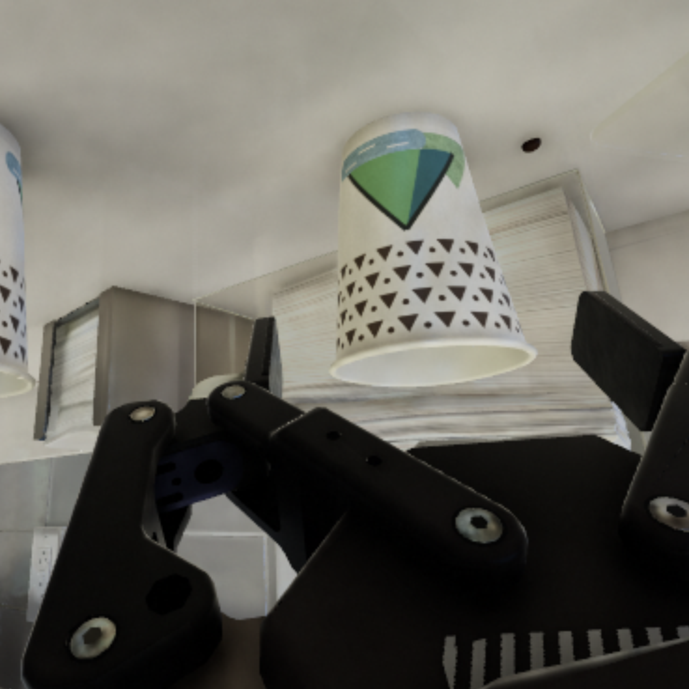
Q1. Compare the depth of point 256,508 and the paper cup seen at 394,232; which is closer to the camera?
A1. point 256,508

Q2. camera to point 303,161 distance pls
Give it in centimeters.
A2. 27.3 centimeters

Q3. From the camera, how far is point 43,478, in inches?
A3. 29.5 inches

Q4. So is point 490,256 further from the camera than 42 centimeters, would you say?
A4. nope

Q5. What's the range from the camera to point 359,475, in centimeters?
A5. 8.2 centimeters

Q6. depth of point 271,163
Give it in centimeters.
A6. 27.1 centimeters

